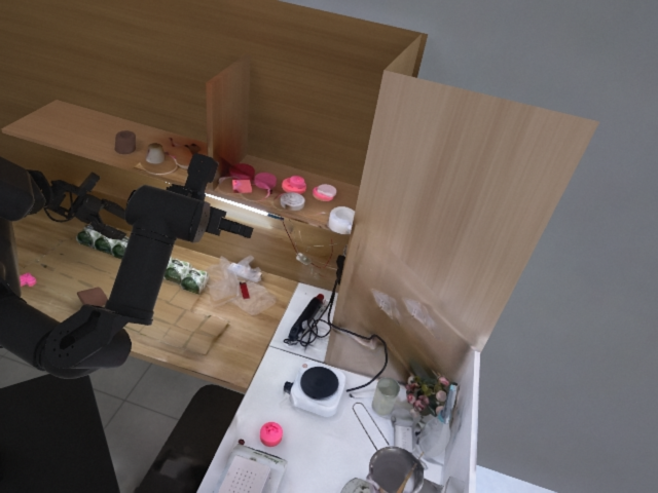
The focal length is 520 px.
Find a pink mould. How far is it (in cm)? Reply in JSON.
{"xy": [275, 437], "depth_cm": 133.0}
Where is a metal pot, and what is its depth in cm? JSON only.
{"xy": [394, 471], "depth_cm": 110.5}
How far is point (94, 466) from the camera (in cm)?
165.4
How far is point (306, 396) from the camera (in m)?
1.40
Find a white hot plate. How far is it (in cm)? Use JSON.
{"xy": [315, 390], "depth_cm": 140.9}
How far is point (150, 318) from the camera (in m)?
0.89
